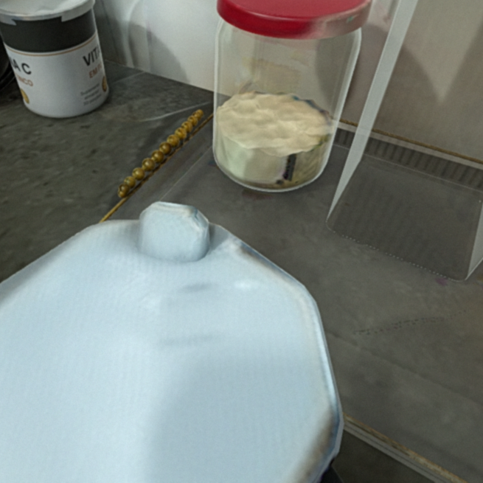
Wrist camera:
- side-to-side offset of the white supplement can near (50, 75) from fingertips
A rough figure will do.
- Best guess: 13 centimeters left.
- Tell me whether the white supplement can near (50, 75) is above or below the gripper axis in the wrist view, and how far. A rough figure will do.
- Looks like 3 centimeters up.
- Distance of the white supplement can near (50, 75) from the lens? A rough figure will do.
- Maybe 39 centimeters.
